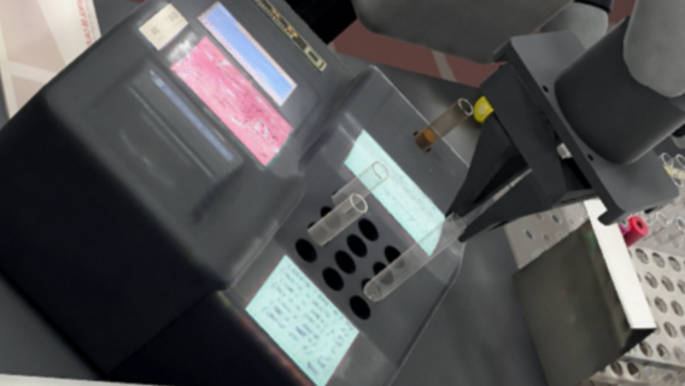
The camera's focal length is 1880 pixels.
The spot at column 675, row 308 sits 53 inches from the camera.
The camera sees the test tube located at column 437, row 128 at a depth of 45 inches.
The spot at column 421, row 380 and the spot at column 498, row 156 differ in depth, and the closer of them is the spot at column 498, row 156.
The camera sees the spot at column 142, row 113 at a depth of 37 inches.
